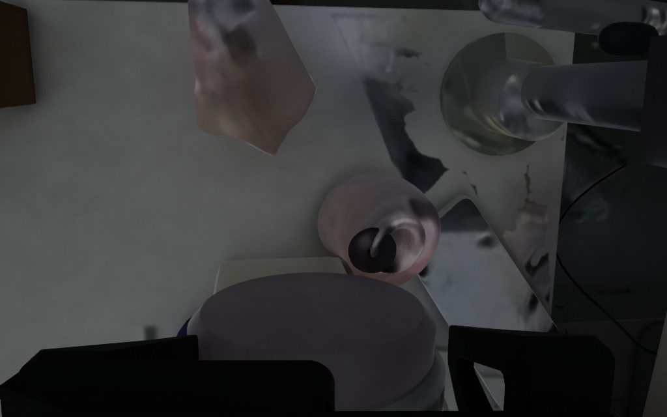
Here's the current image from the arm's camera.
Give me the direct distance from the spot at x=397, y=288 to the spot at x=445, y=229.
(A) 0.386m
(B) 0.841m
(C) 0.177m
(C)
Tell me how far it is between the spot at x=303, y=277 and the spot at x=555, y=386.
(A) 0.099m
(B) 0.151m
(B)
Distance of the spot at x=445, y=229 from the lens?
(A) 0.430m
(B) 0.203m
(A)
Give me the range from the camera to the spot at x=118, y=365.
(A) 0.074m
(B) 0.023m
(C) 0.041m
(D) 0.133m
(D)
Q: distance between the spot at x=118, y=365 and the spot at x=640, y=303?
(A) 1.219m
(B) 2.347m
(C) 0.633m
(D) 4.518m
(A)
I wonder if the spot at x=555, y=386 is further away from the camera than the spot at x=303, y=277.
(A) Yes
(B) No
(B)
